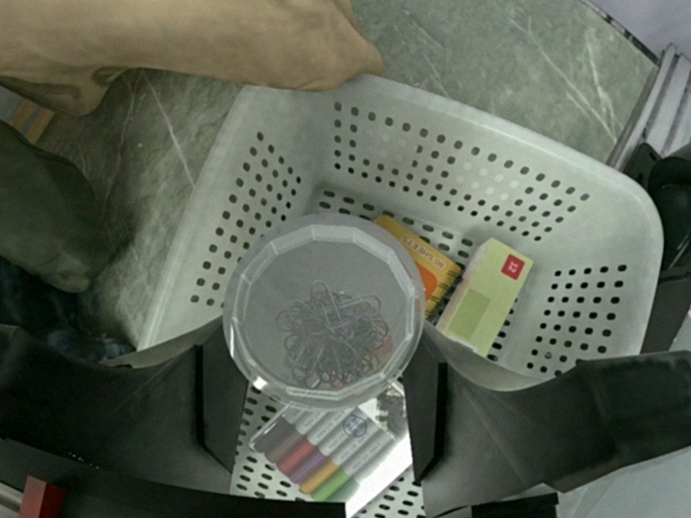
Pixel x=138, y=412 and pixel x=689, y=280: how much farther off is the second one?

21cm

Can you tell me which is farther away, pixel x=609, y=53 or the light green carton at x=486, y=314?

pixel x=609, y=53

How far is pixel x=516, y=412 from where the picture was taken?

5cm

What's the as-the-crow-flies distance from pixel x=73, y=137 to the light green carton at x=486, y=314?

42cm

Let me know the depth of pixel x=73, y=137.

33cm

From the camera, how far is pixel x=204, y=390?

9cm

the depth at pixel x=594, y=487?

26cm

